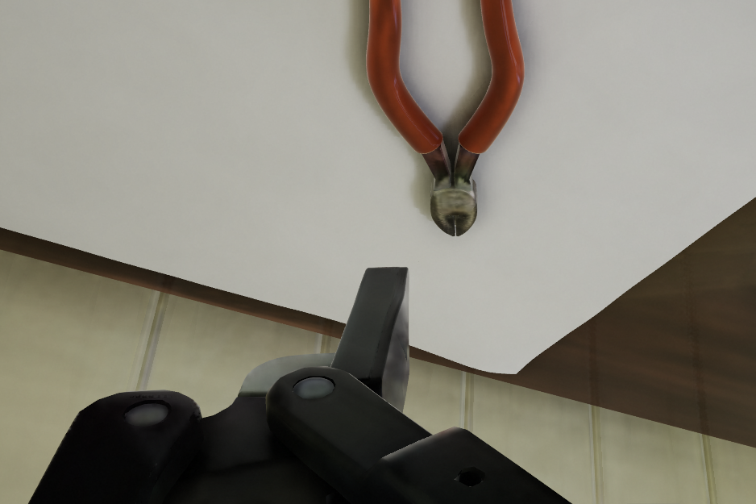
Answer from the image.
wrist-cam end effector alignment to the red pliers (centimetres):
3 left; 3 up
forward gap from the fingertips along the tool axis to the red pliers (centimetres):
12
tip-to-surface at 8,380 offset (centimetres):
23 left; 13 down; 19 forward
